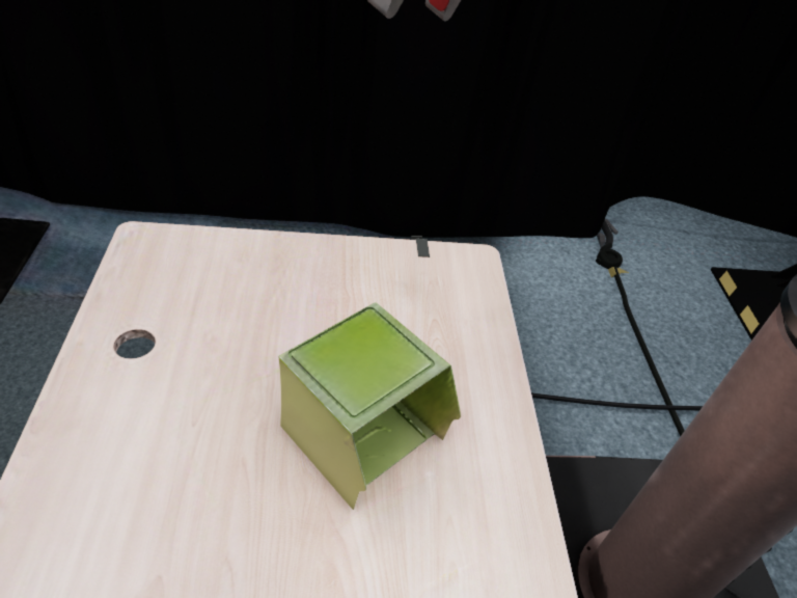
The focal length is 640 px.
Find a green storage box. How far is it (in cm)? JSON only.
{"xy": [378, 389], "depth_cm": 65.0}
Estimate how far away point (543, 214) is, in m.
2.062
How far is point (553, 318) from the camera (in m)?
1.842
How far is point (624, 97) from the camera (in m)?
1.786
